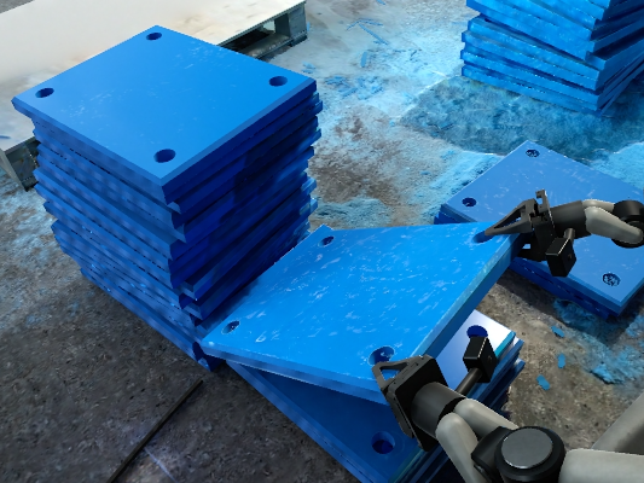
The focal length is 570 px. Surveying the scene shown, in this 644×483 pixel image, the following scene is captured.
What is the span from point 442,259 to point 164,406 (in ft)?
2.383

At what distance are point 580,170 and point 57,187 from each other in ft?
4.388

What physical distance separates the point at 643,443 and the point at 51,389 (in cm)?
120.9

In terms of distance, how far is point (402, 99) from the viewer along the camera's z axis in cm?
208.3

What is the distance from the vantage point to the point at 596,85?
5.644 feet

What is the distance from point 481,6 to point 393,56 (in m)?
0.459

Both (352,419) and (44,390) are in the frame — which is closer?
(352,419)

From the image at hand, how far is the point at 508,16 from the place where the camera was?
72.78 inches

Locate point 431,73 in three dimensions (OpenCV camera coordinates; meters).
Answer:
(0.412, -0.633, 2.169)

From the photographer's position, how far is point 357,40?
2.440m

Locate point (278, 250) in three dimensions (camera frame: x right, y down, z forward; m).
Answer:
(-0.102, 0.021, 1.343)

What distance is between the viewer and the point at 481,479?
0.582 meters

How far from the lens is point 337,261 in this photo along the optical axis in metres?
1.108

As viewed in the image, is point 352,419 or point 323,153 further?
point 323,153

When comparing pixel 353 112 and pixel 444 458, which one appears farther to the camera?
pixel 353 112

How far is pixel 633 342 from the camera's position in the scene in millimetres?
1298

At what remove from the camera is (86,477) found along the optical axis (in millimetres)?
1162
